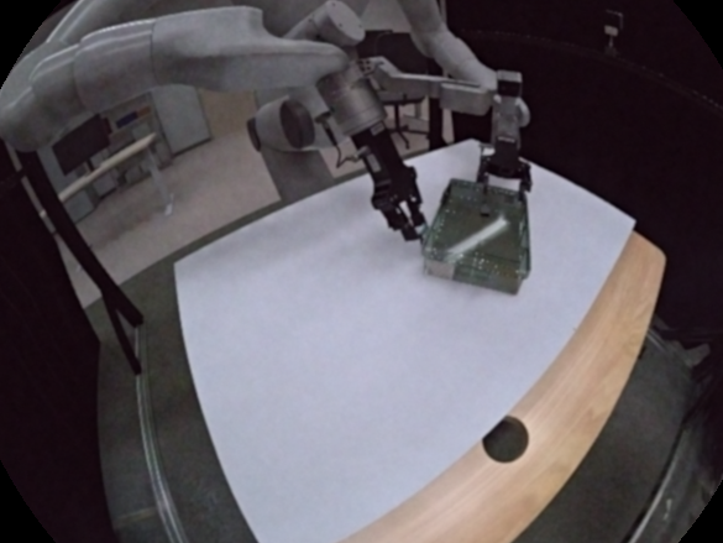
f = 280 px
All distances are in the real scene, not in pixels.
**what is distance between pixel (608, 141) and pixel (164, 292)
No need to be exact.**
About 251 cm apart.

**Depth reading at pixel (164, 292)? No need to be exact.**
Close to 142 cm.

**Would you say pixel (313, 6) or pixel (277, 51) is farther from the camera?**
I think pixel (313, 6).

